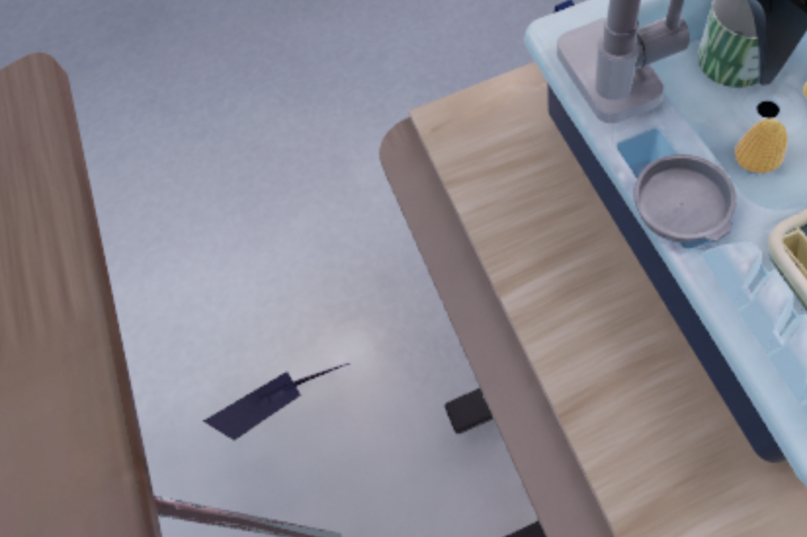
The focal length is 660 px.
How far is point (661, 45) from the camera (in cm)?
44.1
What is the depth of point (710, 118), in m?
0.536
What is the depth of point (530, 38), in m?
0.515
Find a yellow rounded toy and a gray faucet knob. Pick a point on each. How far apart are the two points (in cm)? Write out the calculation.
Yellow rounded toy: at (772, 133), depth ≈ 48.2 cm
Gray faucet knob: at (655, 47), depth ≈ 44.1 cm
Offset in the image plane ≈ 10.8 cm
Depth offset = 48.2 − 44.1 = 4.1 cm
Total distance = √(offset in the image plane² + depth offset²) = √(10.8² + 4.1²) = 11.6 cm
